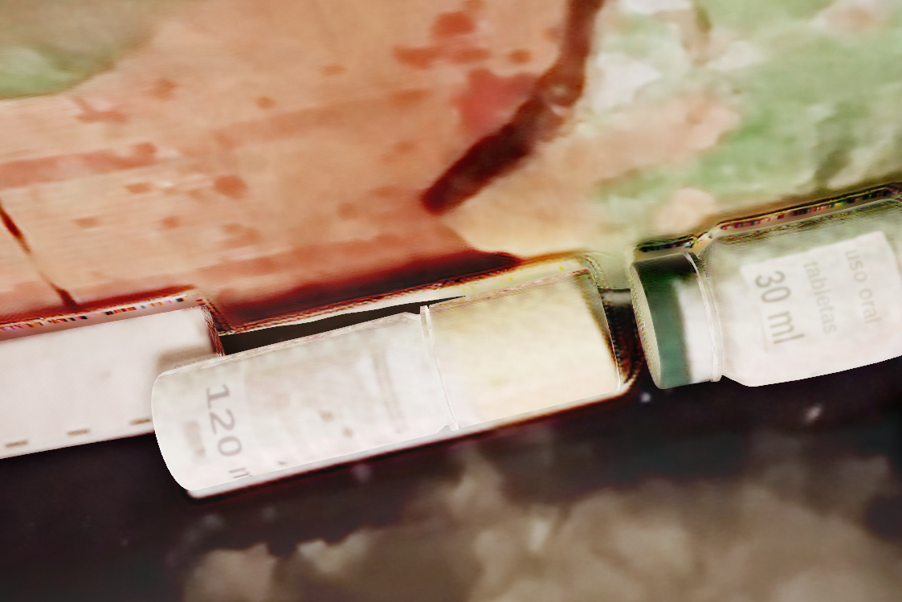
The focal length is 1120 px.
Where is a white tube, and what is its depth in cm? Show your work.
Pixel: (261, 429)
Opposite edges: (157, 439), (440, 367)
Apparent size = √((440 − 157)² + (439 − 367)²) = 292 px
Actual size ≈ 9.8 cm
Depth = focal length × actual size ÷ apparent size = 1120 × 9.8 ÷ 292 = 37.6 cm
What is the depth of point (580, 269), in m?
0.378
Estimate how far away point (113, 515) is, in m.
0.404
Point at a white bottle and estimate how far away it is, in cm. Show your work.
Pixel: (883, 248)
Opposite edges: (801, 219), (835, 371)
Apparent size = √((835 − 801)² + (371 − 219)²) = 156 px
Actual size ≈ 5.1 cm
Depth = focal length × actual size ÷ apparent size = 1120 × 5.1 ÷ 156 = 36.6 cm
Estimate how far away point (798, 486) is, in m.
0.373
